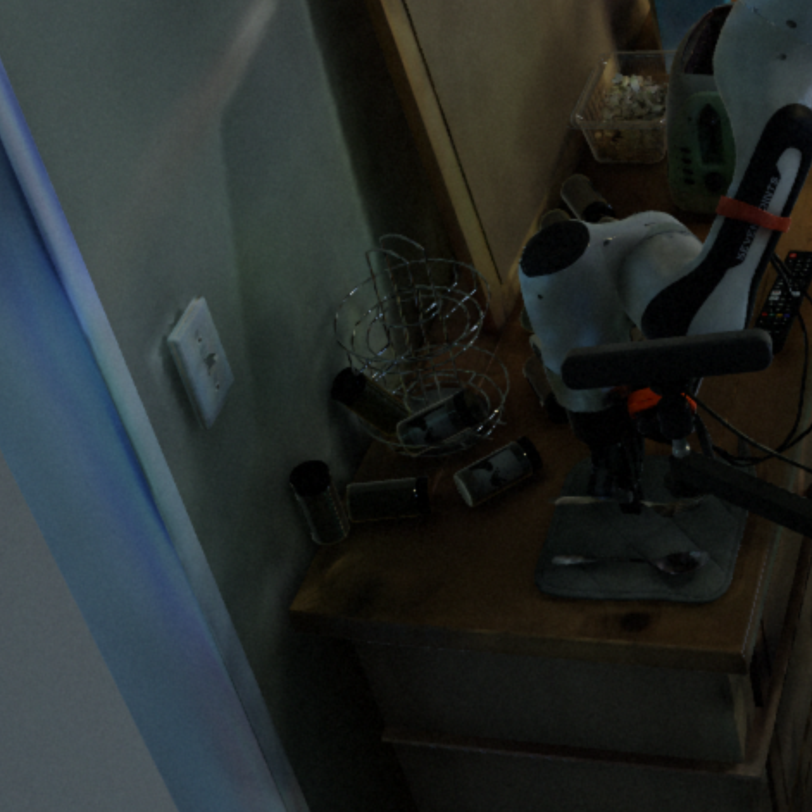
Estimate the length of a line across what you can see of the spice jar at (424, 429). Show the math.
Physical size: about 7.5 cm
Edge pixels: (400, 442), (456, 413)
Size in the image = sqrt((456 - 400)^2 + (442 - 413)^2) = 63 px
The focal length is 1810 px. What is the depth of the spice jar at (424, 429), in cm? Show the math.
Distance from the camera = focal length * physical size / size in the image = 1810 * 7.5 / 63 = 215.5 cm
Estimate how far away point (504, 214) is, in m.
2.241
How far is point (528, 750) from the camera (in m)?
2.090
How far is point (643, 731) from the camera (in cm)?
202.9
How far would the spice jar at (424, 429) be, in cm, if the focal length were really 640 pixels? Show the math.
Distance from the camera = focal length * physical size / size in the image = 640 * 7.5 / 63 = 76.2 cm
